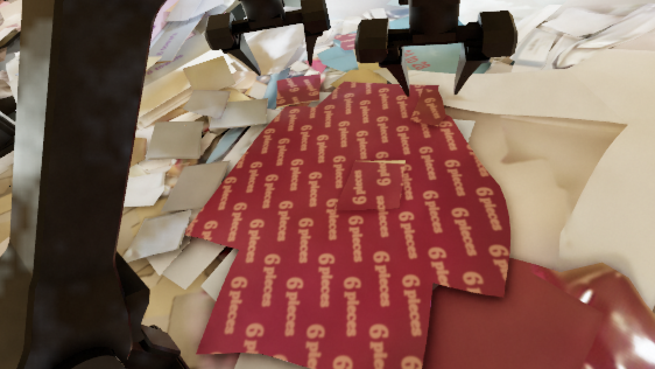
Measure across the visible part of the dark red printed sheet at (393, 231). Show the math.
True size: about 38.0 cm
Opposite edges: (205, 205), (510, 248)
Size in pixels = sqrt((510 - 205)^2 + (248 - 205)^2) = 308 px
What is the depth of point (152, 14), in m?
0.15
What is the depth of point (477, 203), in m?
0.38
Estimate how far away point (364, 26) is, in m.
0.41
